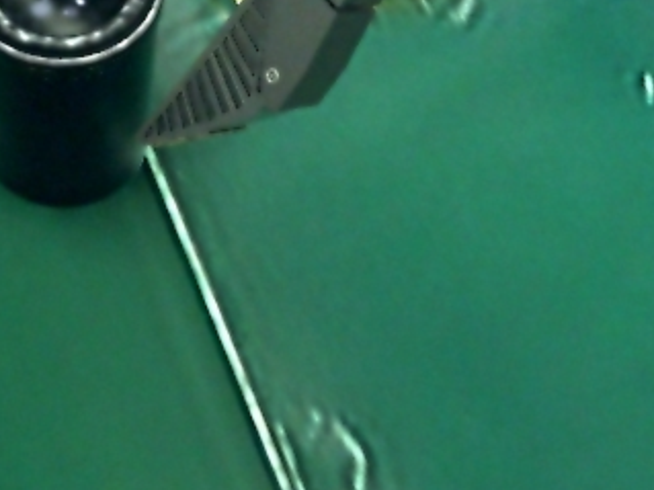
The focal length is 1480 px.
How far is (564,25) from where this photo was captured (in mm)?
581

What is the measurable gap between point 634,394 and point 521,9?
0.159 meters

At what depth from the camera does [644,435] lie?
1.687 ft

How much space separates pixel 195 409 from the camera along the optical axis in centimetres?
49.3

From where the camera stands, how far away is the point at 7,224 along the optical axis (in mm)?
510

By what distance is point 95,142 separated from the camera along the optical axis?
1.565 ft

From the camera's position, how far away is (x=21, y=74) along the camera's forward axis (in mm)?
436

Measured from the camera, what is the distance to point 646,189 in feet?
1.822

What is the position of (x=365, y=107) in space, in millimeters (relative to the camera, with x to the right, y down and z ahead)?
(14, -51, 552)

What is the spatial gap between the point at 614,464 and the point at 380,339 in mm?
89

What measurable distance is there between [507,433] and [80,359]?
147mm

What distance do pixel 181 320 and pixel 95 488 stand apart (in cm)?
6.6

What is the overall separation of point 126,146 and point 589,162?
0.577ft

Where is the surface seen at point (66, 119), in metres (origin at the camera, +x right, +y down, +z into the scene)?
(-0.081, -0.039, 0.459)

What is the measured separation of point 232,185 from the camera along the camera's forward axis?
53.0 cm

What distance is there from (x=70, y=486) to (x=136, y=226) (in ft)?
0.316

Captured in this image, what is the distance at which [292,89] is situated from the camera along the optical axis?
418 millimetres

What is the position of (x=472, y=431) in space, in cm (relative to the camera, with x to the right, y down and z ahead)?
(4.9, 6.3, 50.5)
